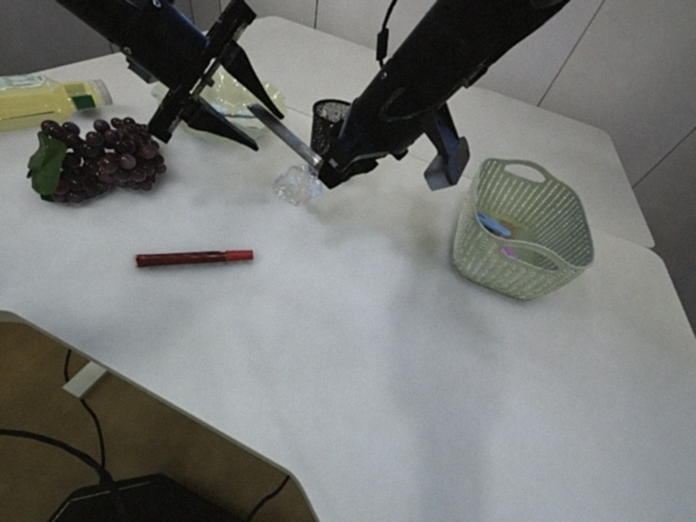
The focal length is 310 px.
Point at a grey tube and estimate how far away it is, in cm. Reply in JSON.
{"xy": [301, 151], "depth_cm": 34.7}
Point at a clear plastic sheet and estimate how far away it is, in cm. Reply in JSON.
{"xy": [297, 176], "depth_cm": 49.1}
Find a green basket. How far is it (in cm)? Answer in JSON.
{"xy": [540, 286], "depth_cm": 38.4}
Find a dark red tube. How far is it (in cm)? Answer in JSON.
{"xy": [185, 257], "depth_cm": 36.2}
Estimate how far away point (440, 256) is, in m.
0.461
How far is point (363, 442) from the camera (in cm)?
28.3
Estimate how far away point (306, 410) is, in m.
0.292
